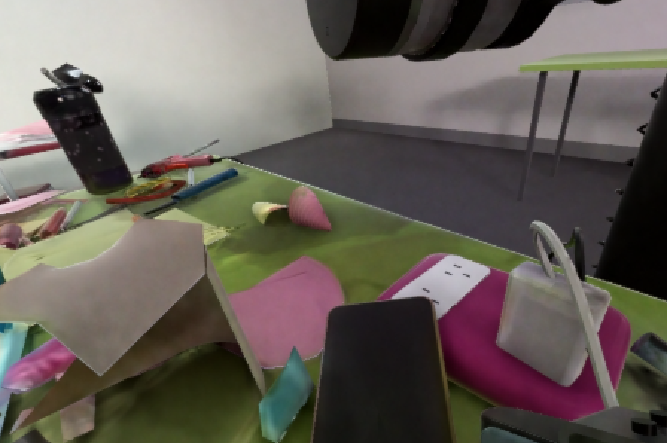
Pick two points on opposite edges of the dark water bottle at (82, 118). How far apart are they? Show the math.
Physical size ≈ 24.3 cm
Endpoints: (53, 70), (125, 188)
Size in pixels = √((125 - 53)² + (188 - 70)²) = 138 px
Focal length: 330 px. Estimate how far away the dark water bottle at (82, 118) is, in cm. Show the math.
Distance from the camera = focal length × physical size / size in pixels = 330 × 24.3 / 138 = 58.1 cm
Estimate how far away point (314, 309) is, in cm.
28.5
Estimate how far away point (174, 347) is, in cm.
22.7
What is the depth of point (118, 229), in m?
0.46
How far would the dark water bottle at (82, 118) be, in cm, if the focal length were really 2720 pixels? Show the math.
Distance from the camera = focal length × physical size / size in pixels = 2720 × 24.3 / 138 = 479.0 cm
